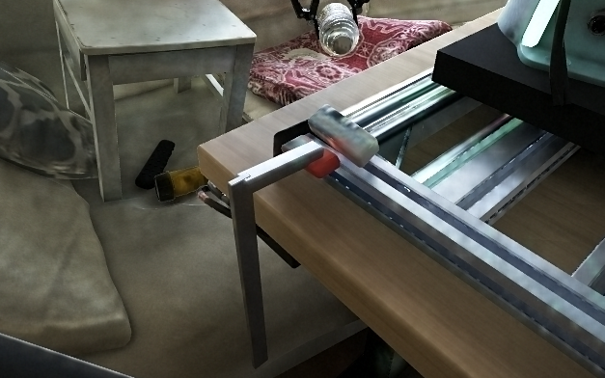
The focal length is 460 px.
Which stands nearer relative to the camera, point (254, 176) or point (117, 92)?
point (254, 176)

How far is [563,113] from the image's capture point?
0.29m

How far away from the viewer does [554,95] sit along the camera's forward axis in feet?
0.92

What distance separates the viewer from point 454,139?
355 millimetres

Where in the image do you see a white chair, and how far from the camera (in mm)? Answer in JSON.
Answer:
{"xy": [131, 13], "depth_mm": 726}

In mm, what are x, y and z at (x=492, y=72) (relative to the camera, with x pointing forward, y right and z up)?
(316, 131, 80)

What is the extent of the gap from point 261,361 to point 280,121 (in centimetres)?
19.9

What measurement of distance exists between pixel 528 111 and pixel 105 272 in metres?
0.55

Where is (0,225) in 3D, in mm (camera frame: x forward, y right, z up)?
(556, -367, -44)

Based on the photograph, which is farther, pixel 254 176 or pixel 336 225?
pixel 336 225

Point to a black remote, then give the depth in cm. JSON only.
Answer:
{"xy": [147, 175], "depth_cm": 85.0}

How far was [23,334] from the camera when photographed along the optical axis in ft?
1.73

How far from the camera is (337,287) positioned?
0.27m

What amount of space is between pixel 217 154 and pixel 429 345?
0.20 meters

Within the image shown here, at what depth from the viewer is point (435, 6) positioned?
4.517 feet

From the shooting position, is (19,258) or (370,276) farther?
(19,258)

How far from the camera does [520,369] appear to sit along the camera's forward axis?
217mm

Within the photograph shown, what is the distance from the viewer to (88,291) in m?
0.59

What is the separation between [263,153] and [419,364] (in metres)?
0.18
